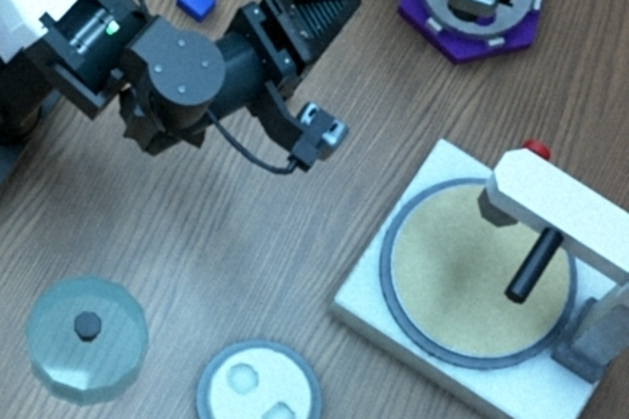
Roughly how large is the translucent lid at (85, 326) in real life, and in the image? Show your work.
Actual size ≈ 11.8 cm
Edges: (76, 276), (99, 402)
Size in the image = √((99 − 76)² + (402 − 276)²) = 128 px
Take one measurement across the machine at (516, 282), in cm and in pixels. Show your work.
Actual size ≈ 25.3 cm
Edges: (397, 203), (620, 352)
Size in the image = √((620 − 397)² + (352 − 203)²) = 268 px
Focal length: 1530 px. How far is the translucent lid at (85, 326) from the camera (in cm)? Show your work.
Depth = focal length × actual size / size in the image = 1530 × 11.8 / 128 = 141.0 cm
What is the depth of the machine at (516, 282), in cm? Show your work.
Depth = focal length × actual size / size in the image = 1530 × 25.3 / 268 = 144.4 cm
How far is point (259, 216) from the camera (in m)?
1.491
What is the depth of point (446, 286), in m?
1.426
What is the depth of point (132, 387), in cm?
143.7
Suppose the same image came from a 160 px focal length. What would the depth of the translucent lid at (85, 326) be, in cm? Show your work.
Depth = focal length × actual size / size in the image = 160 × 11.8 / 128 = 14.8 cm
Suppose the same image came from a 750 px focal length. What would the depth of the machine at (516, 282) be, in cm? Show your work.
Depth = focal length × actual size / size in the image = 750 × 25.3 / 268 = 70.8 cm
